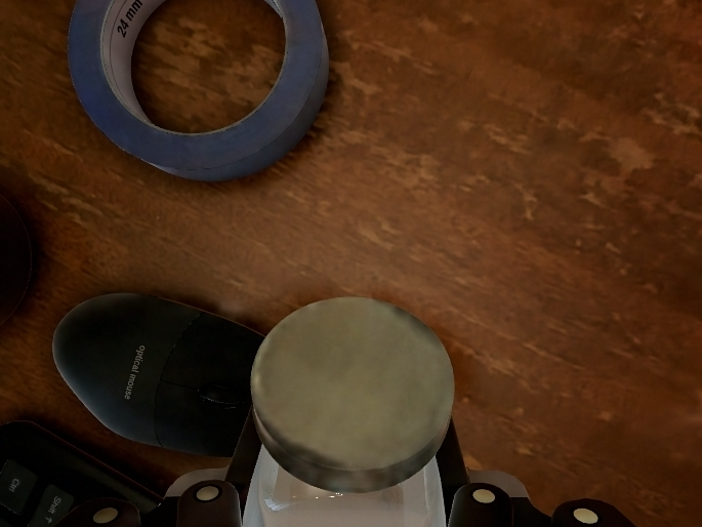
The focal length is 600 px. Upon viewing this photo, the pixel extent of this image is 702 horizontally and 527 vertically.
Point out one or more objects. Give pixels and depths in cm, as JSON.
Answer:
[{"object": "black mouse", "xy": [149, 349], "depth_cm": 24.8}, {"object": "blue tape roll", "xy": [106, 89], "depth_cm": 25.7}]

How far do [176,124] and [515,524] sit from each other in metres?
0.233

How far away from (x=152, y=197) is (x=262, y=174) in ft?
0.175

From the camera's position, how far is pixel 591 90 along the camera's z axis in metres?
0.271

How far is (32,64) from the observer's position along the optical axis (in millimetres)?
289

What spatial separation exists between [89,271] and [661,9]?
0.954ft

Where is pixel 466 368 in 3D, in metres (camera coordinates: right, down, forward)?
(0.053, 0.048, 0.270)

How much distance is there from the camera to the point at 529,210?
0.271 metres

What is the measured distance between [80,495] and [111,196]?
0.441 feet

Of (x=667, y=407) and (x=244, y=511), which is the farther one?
(x=667, y=407)

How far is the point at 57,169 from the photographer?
28.6 centimetres

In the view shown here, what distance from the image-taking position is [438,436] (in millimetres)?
122

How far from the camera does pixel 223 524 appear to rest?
112 mm

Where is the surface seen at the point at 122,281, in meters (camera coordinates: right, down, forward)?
(-0.107, 0.008, 0.282)

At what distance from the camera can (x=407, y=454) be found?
117 mm

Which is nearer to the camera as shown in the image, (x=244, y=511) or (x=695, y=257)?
(x=244, y=511)

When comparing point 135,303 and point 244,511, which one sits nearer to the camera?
point 244,511

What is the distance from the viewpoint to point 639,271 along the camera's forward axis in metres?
0.267
